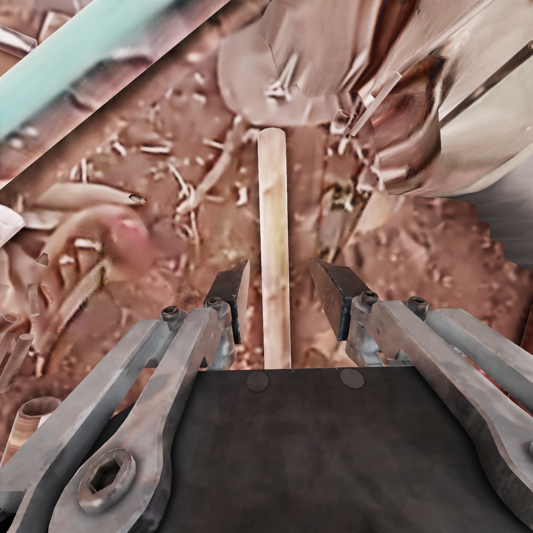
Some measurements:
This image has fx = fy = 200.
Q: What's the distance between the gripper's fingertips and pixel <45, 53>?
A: Something like 16.7 cm.
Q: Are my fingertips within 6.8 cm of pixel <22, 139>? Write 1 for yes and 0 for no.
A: 0
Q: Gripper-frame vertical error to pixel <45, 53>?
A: Move 11.0 cm up.
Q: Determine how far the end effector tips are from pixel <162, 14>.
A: Around 15.5 cm to pixel <162, 14>.
